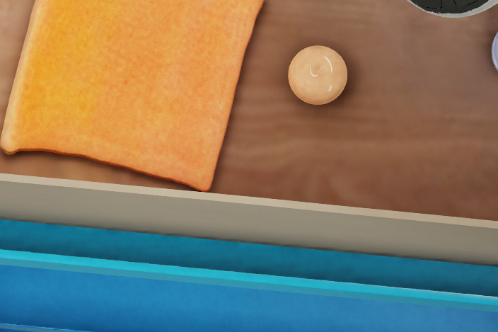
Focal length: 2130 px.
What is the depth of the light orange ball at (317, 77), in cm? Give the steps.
Physical size ≈ 4.0 cm
Edges: (317, 45), (317, 104)
Size in pixels = 104 - 45 = 59 px
Depth = focal length * physical size / size in pixels = 2130 * 4.0 / 59 = 144.4 cm
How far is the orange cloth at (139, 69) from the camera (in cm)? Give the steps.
Physical size ≈ 14.9 cm
Edges: (24, 43), (234, 92)
Size in pixels = sqrt((234 - 24)^2 + (92 - 43)^2) = 216 px
Depth = focal length * physical size / size in pixels = 2130 * 14.9 / 216 = 146.9 cm
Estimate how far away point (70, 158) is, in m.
1.459
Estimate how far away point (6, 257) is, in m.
1.431
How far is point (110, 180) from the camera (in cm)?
145.6
